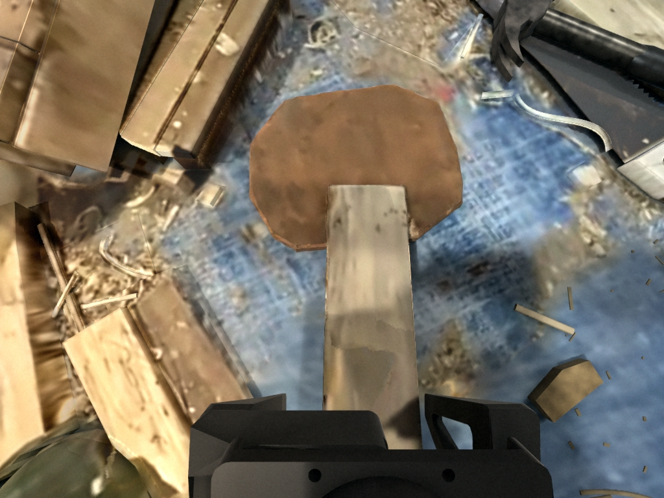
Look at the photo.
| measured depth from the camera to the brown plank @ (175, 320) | 25.0 centimetres |
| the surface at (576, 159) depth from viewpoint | 29.3 centimetres |
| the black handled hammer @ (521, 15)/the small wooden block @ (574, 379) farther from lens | the black handled hammer |
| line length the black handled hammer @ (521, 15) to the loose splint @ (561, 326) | 28.6 centimetres |
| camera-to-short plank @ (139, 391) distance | 23.3 centimetres |
